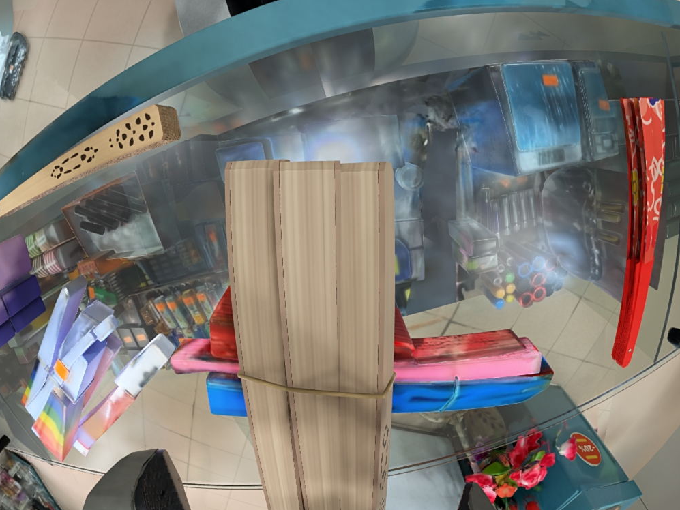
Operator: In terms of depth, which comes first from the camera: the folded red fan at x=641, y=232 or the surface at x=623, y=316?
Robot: The folded red fan at x=641, y=232 sits closer.
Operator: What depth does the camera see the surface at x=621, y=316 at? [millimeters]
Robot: The camera is 209 millimeters from the surface at x=621, y=316.
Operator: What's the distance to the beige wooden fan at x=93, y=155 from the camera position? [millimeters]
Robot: Close to 151 millimeters.
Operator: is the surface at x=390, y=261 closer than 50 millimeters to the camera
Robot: nope
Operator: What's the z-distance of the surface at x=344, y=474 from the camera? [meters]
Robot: It's 0.133 meters away.
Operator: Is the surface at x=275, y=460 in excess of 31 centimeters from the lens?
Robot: nope
